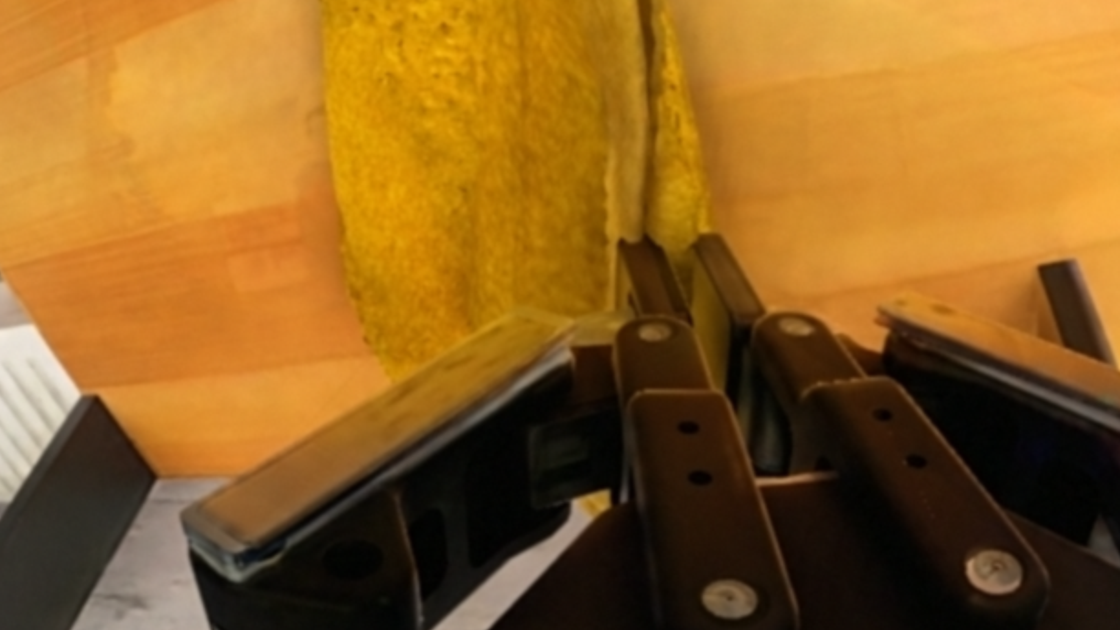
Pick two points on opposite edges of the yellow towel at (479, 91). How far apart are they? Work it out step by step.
Physical span ≈ 8.2 cm
Edge pixels: (326, 115), (682, 60)
Span in pixels = sqrt((682 - 326)^2 + (115 - 60)^2) = 360 px
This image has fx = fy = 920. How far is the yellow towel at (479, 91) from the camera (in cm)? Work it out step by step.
Depth = focal length * physical span / span in pixels = 920 * 8.2 / 360 = 21.0 cm
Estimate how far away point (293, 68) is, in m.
0.23
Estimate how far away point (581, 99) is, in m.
0.17
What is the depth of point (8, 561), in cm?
27.1
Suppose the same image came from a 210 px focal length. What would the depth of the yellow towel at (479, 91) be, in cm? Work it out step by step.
Depth = focal length * physical span / span in pixels = 210 * 8.2 / 360 = 4.8 cm
